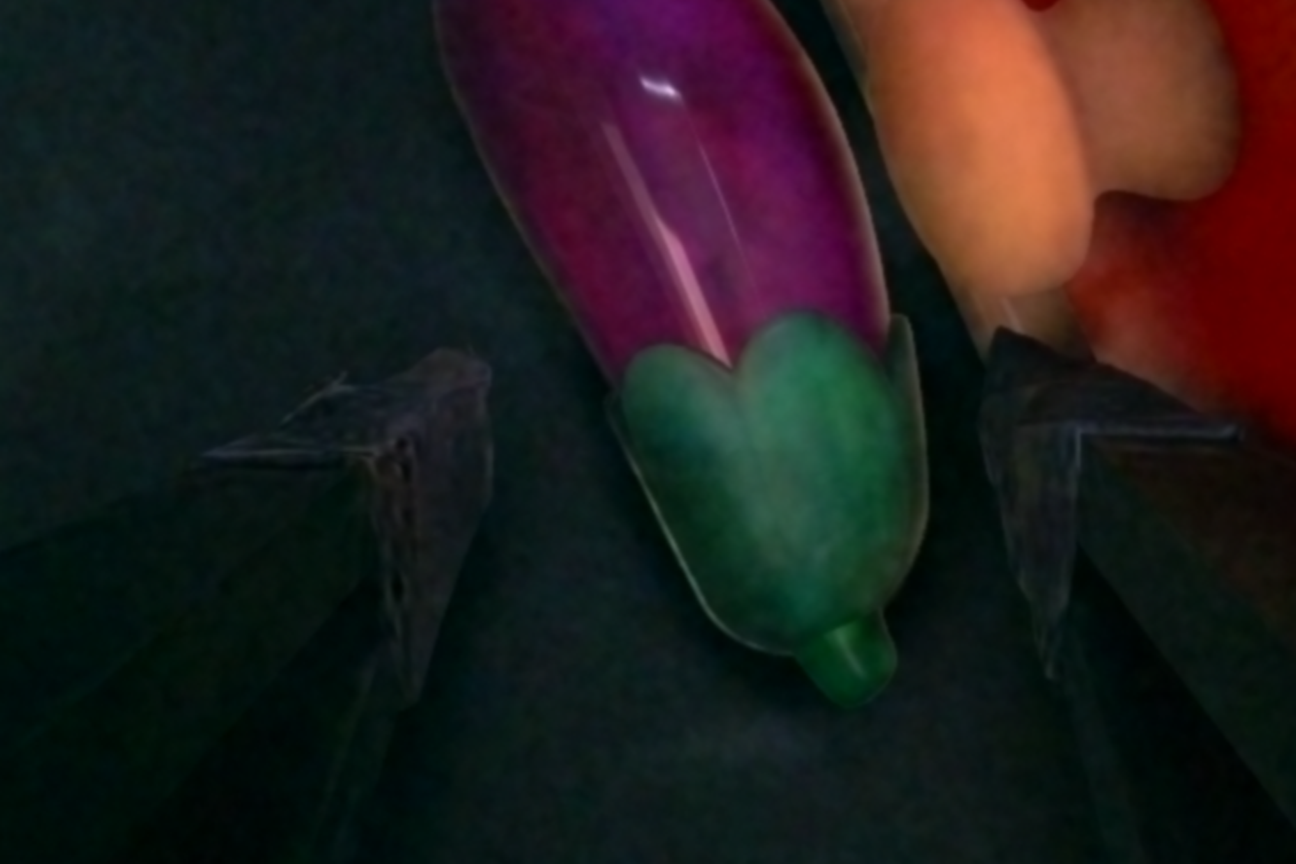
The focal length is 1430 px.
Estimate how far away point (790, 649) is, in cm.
12.6
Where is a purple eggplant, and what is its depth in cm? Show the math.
Location: (714, 241)
Edge pixels: (582, 342), (866, 205)
Size in the image = sqrt((866 - 582)^2 + (342 - 205)^2) = 315 px
True size ≈ 3.0 cm
Distance from the camera = focal length * true size / size in the image = 1430 * 3.0 / 315 = 13.6 cm
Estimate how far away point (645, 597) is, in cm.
14.4
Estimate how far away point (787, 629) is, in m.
0.123
